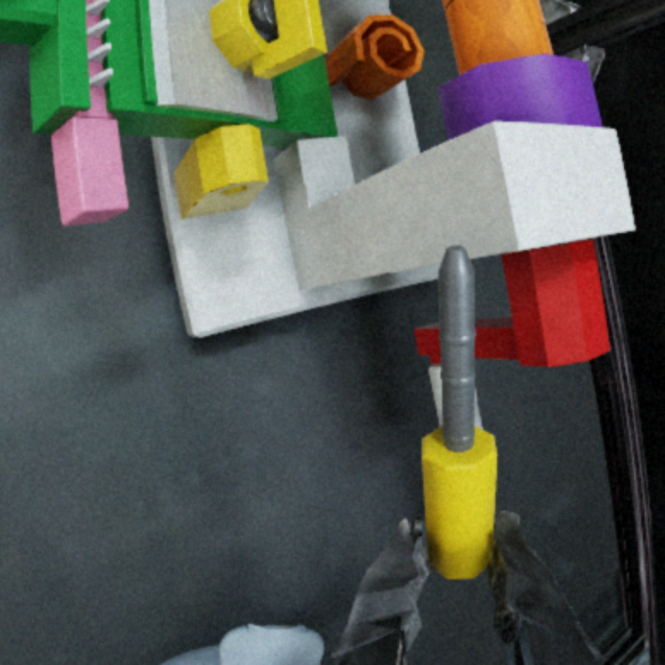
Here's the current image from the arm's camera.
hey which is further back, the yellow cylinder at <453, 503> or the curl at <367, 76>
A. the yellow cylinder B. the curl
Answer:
B.
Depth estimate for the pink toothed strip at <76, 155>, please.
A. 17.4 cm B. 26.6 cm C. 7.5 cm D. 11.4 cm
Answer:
D.
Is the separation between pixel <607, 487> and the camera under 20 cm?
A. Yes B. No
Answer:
B.
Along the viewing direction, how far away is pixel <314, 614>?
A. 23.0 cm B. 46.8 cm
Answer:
A.
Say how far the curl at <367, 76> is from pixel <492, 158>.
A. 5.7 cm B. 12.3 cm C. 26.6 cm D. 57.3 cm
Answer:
B.
